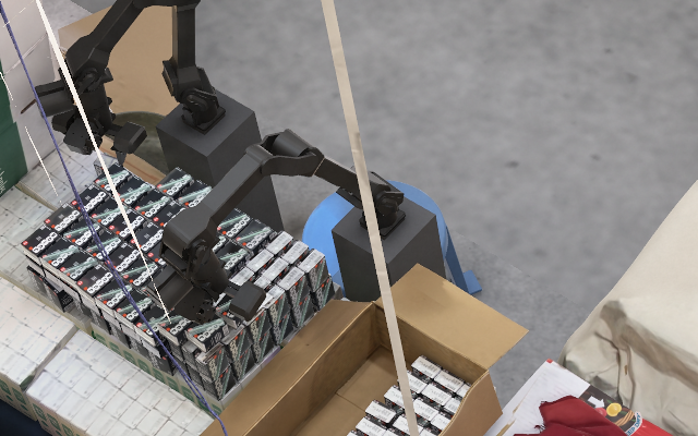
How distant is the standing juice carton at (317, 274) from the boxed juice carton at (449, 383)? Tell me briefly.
My estimate is 1.1 ft.

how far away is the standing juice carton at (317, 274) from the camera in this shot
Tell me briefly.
13.5 ft, roughly.

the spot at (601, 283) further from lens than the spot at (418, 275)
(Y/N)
Y.

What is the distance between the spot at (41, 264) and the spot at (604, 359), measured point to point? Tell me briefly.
My estimate is 3.5 ft.

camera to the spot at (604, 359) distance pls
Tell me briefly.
It's roughly 13.9 ft from the lens.

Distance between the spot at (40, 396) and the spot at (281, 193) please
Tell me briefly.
Straight line: 4.8 ft.

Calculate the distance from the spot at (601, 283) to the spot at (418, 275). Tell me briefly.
I get 4.2 ft.

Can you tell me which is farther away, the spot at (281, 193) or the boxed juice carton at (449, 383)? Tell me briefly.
The spot at (281, 193) is farther.

